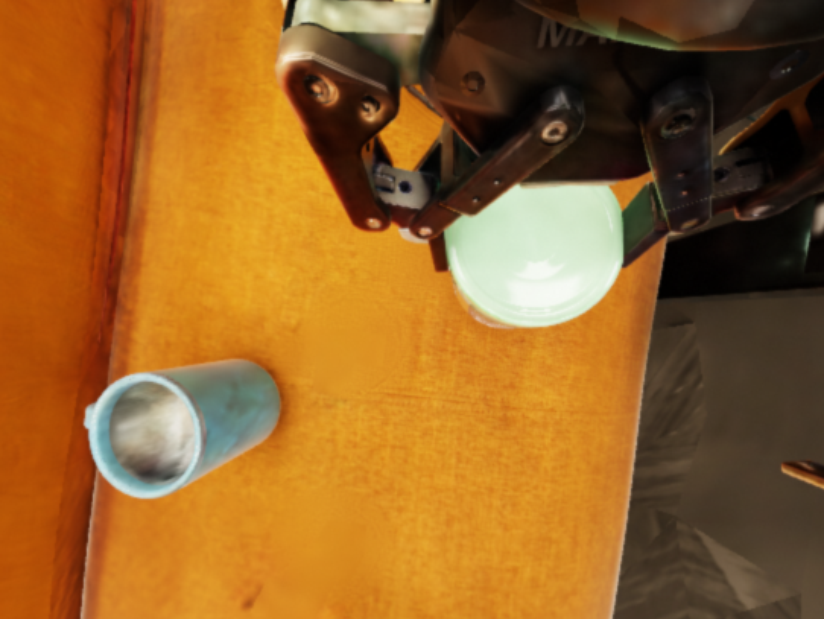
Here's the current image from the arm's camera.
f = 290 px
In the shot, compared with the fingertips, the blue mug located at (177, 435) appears lower.
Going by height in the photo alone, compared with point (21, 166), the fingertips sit lower.
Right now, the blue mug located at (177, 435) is 0.304 m from the gripper tips.
